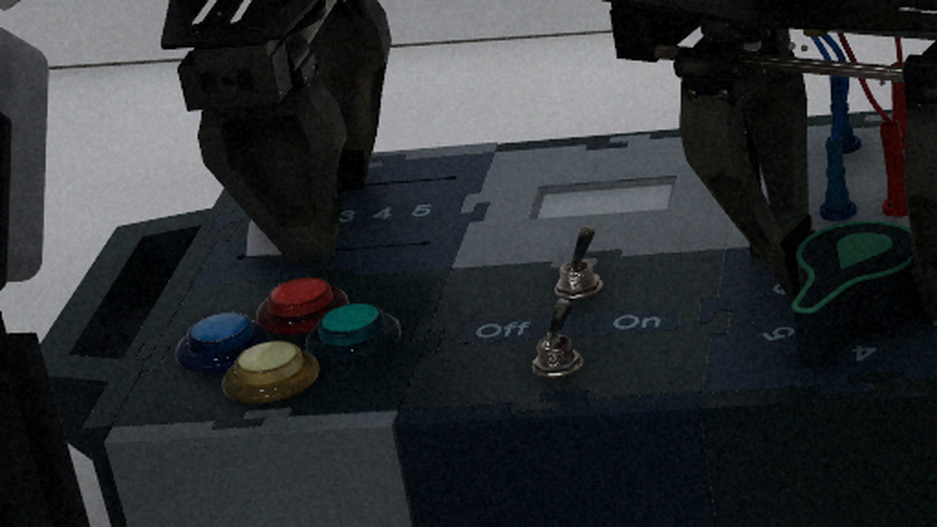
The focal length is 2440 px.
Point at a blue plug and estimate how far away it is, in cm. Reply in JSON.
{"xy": [837, 167], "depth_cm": 86.5}
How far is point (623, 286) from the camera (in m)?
0.851
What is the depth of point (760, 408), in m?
0.764
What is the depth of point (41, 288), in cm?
112.3
